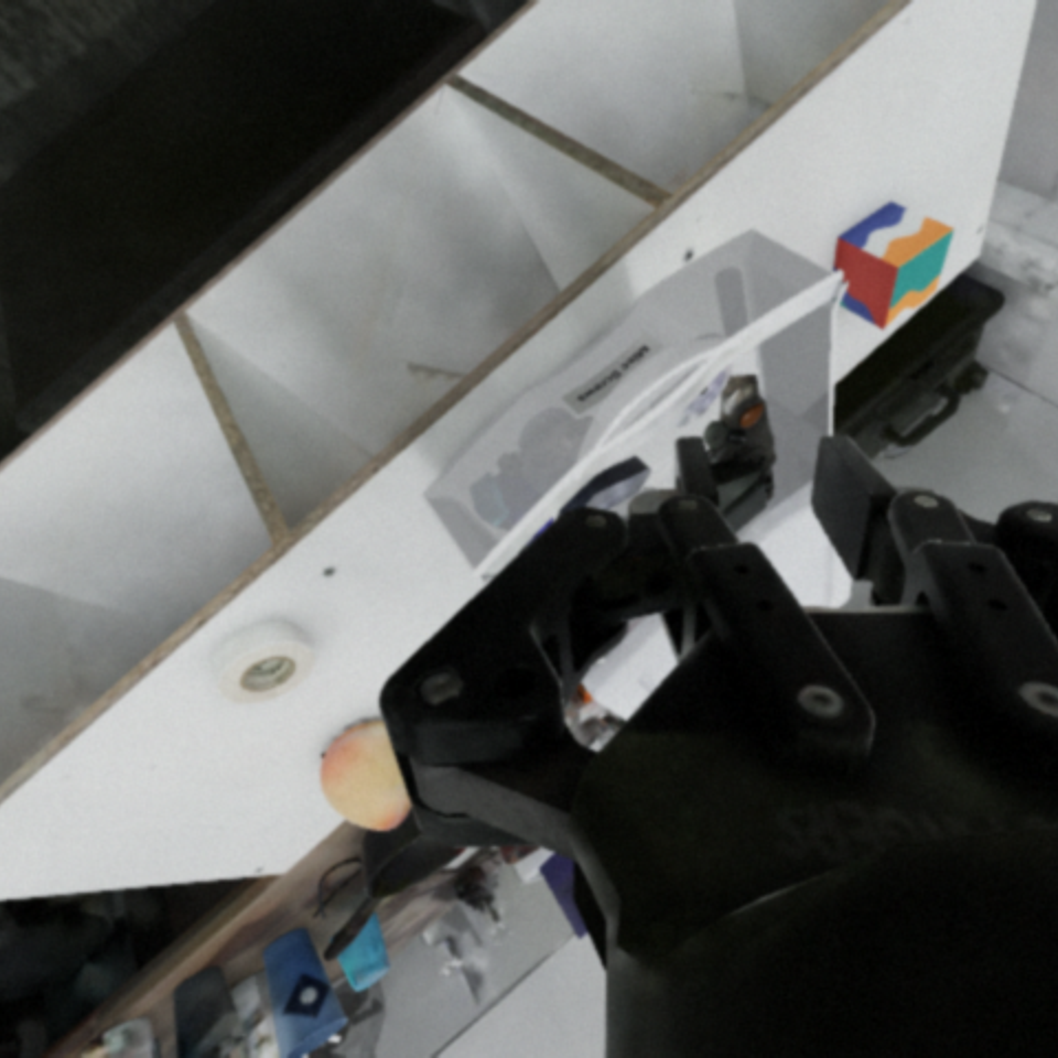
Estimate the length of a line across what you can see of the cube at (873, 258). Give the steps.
True size ≈ 8.8 cm
Endpoints: (835, 242), (936, 286)
Size in the image = √((936 - 835)² + (286 - 242)²) = 110 px
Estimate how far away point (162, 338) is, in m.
0.513
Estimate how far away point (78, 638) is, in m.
0.582
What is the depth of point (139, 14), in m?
0.758
